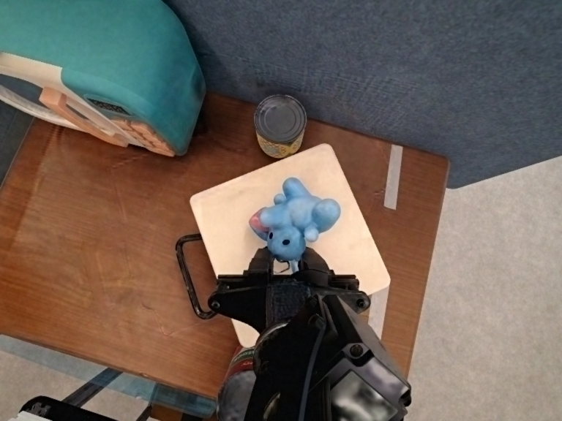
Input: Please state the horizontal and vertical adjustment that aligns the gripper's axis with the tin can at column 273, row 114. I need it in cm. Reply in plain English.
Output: To point right at the tin can at column 273, row 114, I need to shift 1.4cm left and 12.2cm up.
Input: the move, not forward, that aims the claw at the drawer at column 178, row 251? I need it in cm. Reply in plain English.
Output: Depth aside, aligning with the drawer at column 178, row 251 needs a move of 12.4cm left and 3.3cm down.
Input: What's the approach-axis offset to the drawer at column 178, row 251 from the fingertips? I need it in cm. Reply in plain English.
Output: Looking down the gripper's axis, the fingertips are behind the drawer at column 178, row 251 by 6.4cm.
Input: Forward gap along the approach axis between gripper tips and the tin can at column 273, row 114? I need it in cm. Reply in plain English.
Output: Along where the gripper points, the separation between its tips and the tin can at column 273, row 114 is 12.6cm.
